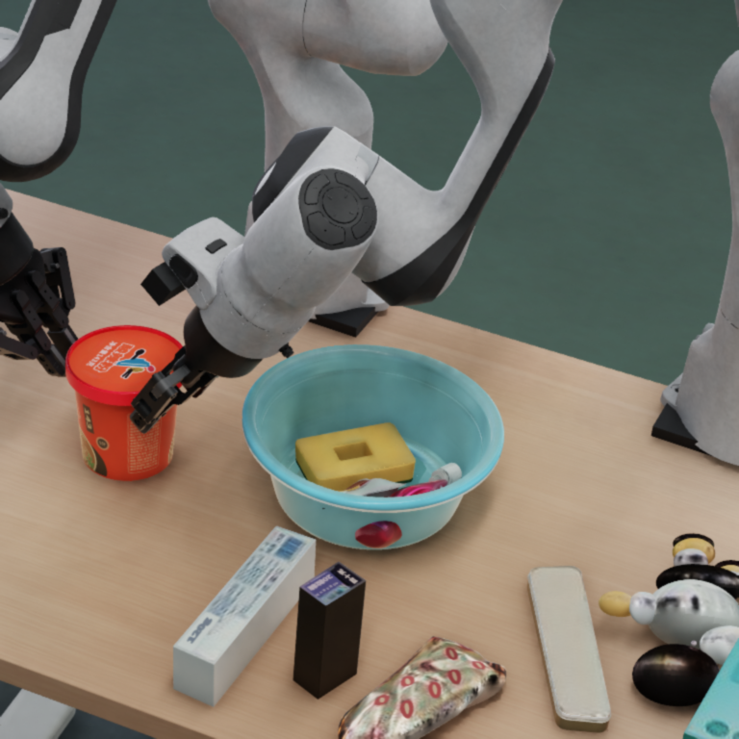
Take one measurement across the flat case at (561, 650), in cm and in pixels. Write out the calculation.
Physical size ≈ 4.9 cm
Edge pixels: (540, 655), (596, 644)
Apparent size = √((596 - 540)² + (655 - 644)²) = 57 px
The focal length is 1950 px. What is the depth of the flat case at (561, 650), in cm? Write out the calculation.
Distance from the camera = focal length · physical size / apparent size = 1950 · 4.9 / 57 = 167.6 cm
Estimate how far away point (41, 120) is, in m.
1.597
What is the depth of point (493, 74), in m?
1.572
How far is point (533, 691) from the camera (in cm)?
165.6
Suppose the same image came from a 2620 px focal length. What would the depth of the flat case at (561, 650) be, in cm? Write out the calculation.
Distance from the camera = focal length · physical size / apparent size = 2620 · 4.9 / 57 = 225.2 cm
